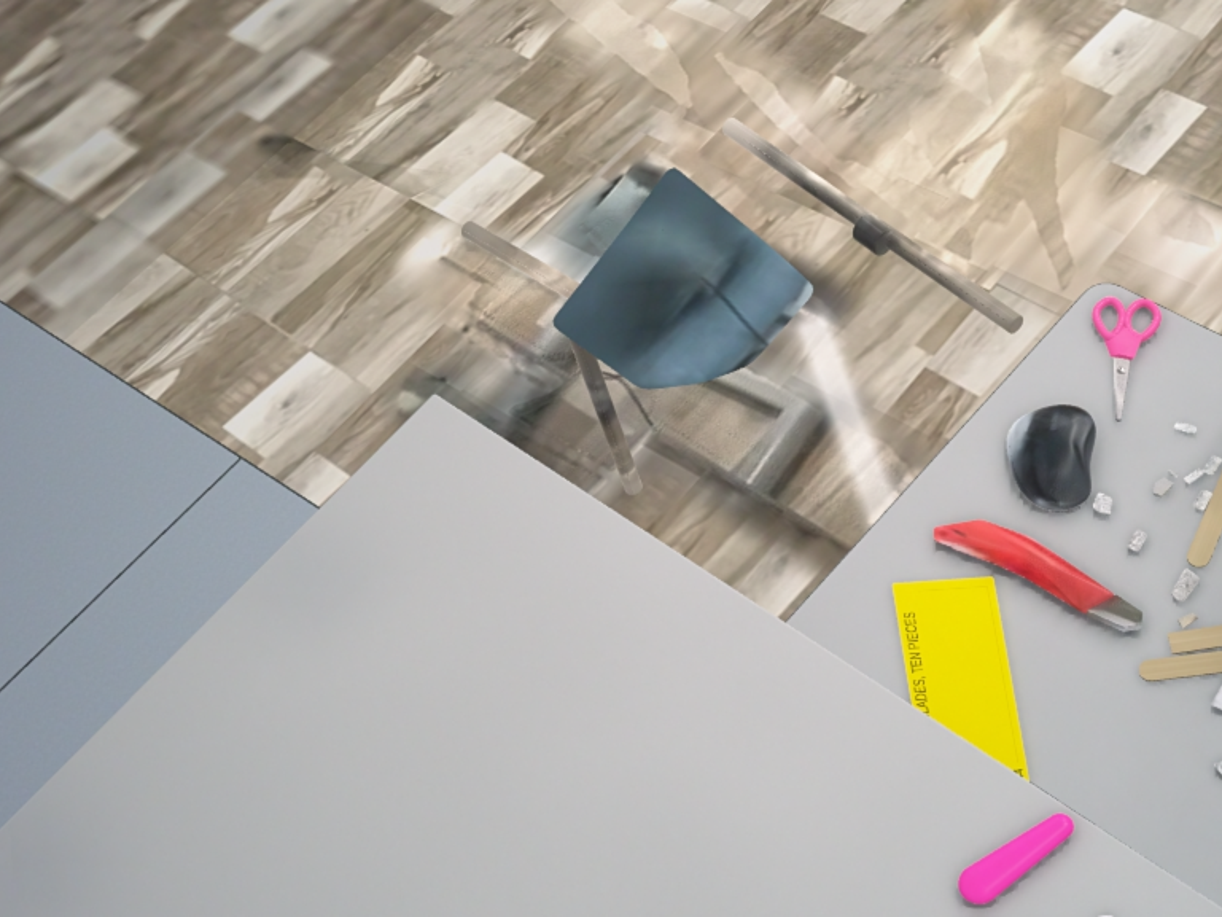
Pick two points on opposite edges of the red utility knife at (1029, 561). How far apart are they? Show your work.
Real span ≈ 18.2 cm
Opposite edges: (952, 523), (1142, 617)
Span in the image = √((1142 − 952)² + (617 − 523)²) = 212 px
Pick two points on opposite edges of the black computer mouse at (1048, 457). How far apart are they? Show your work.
Real span ≈ 7.0 cm
Opposite edges: (1009, 457), (1091, 457)
Span in the image = 1091 − 1009 = 82 px
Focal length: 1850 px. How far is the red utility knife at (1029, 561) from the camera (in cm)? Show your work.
Distance = focal length × real span ÷ span in the image = 1850 × 18.2 ÷ 212 = 158.8 cm
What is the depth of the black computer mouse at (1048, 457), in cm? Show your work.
Distance = focal length × real span ÷ span in the image = 1850 × 7.0 ÷ 82 = 157.9 cm
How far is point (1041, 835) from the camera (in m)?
1.270
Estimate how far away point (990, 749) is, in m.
1.456
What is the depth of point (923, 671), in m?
1.506
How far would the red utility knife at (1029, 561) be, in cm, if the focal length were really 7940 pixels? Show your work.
Distance = focal length × real span ÷ span in the image = 7940 × 18.2 ÷ 212 = 681.6 cm
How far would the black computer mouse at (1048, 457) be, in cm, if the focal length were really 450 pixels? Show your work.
Distance = focal length × real span ÷ span in the image = 450 × 7.0 ÷ 82 = 38.4 cm
